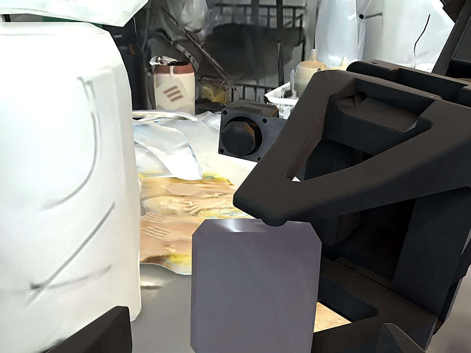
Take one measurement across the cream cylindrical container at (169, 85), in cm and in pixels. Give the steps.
True size ≈ 7.2 cm
Opposite edges: (153, 85), (194, 85)
Size in pixels = 194 - 153 = 41 px
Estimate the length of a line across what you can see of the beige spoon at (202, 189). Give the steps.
True size ≈ 7.8 cm
Opposite edges: (165, 189), (224, 189)
Size in pixels = 224 - 165 = 59 px
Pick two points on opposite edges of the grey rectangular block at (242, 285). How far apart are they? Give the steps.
True size ≈ 3.2 cm
Opposite edges: (191, 285), (318, 287)
Size in pixels = √((318 - 191)² + (287 - 285)²) = 127 px
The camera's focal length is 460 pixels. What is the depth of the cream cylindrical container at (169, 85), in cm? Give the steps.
Distance from the camera = focal length × true size / size in pixels = 460 × 7.2 / 41 = 80.8 cm
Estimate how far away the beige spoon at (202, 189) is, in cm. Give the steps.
Distance from the camera = focal length × true size / size in pixels = 460 × 7.8 / 59 = 60.8 cm
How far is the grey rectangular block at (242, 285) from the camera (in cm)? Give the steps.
Distance from the camera = focal length × true size / size in pixels = 460 × 3.2 / 127 = 11.6 cm
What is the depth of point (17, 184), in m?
0.301
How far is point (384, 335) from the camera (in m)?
0.102
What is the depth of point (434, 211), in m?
0.161
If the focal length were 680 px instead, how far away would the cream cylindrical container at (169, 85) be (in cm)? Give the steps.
Distance from the camera = focal length × true size / size in pixels = 680 × 7.2 / 41 = 119.4 cm
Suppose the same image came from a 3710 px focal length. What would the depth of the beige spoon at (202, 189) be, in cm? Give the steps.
Distance from the camera = focal length × true size / size in pixels = 3710 × 7.8 / 59 = 490.5 cm
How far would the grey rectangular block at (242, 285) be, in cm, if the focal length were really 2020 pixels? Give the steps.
Distance from the camera = focal length × true size / size in pixels = 2020 × 3.2 / 127 = 50.9 cm
